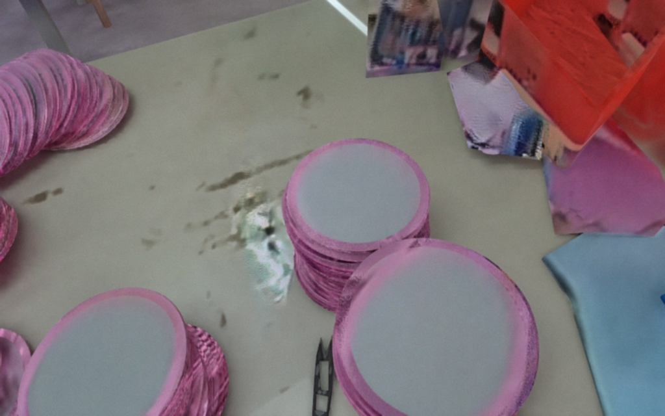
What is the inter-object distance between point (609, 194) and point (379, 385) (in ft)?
1.528

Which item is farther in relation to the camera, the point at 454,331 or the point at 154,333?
the point at 154,333

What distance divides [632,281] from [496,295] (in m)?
0.271

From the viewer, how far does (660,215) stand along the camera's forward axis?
64.1 cm

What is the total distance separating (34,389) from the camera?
1.422 feet

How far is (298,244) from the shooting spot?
0.511 meters

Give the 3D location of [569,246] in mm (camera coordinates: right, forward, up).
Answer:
(320, 620, -52)

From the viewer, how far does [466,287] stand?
1.461ft

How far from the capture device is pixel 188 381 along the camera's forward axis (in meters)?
0.445

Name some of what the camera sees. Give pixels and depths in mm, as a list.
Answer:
- flat pink sheet [599, 201]: 643 mm

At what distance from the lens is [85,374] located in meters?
0.437

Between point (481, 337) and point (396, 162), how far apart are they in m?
0.225

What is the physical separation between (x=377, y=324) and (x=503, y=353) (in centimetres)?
11.5

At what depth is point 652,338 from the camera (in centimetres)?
54.5

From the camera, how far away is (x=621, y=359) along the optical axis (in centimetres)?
53.1

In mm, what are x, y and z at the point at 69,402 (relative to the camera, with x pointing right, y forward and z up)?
(-242, 422, -178)

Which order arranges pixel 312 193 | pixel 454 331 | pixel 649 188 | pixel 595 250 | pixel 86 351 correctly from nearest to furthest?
1. pixel 454 331
2. pixel 86 351
3. pixel 312 193
4. pixel 595 250
5. pixel 649 188
